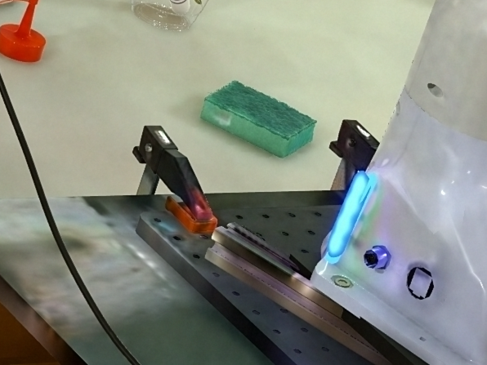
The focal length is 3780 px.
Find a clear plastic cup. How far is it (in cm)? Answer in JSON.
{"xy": [176, 4], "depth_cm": 327.1}
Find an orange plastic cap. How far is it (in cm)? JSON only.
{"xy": [15, 35], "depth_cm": 314.2}
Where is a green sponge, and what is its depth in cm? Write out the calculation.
Pixel: (291, 135)
Endpoints: (210, 94), (308, 143)
Apparent span = √((308 − 210)² + (143 − 94)²) = 110 px
Real span ≈ 9.3 cm
Depth = focal length × real span ÷ apparent span = 3780 × 9.3 ÷ 110 = 319.6 cm
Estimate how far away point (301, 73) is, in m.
3.297
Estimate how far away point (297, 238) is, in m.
2.777
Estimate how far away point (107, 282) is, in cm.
264.1
